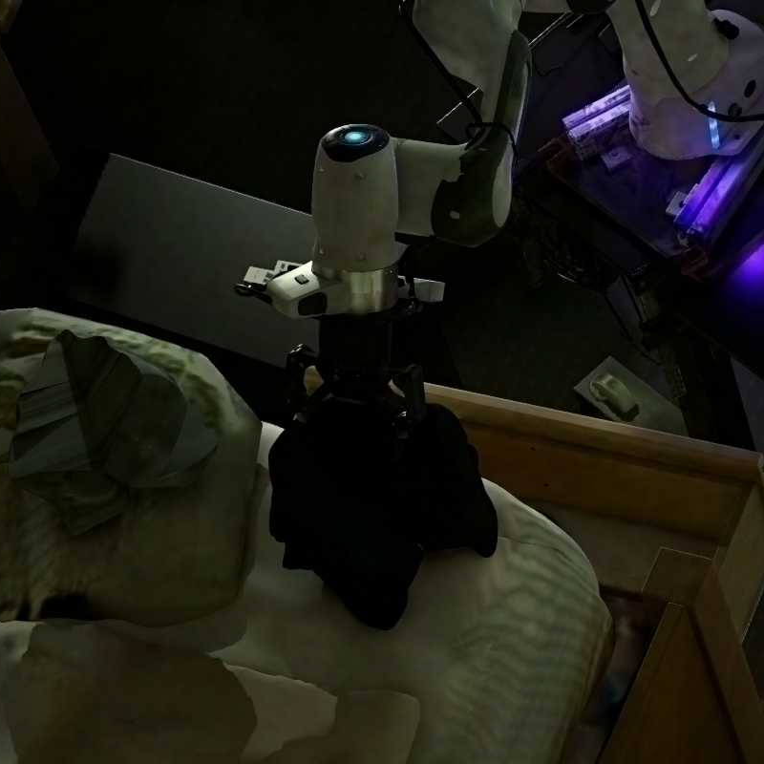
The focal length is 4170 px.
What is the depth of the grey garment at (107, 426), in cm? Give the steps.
Physical size ≈ 19.2 cm
Edge pixels: (43, 499), (161, 367)
Size in the image = √((161 − 43)² + (499 − 367)²) = 177 px
Depth = focal length × physical size / size in the image = 4170 × 19.2 / 177 = 452.3 cm
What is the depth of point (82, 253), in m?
5.663
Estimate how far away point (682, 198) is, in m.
5.111
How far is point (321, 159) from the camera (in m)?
4.178
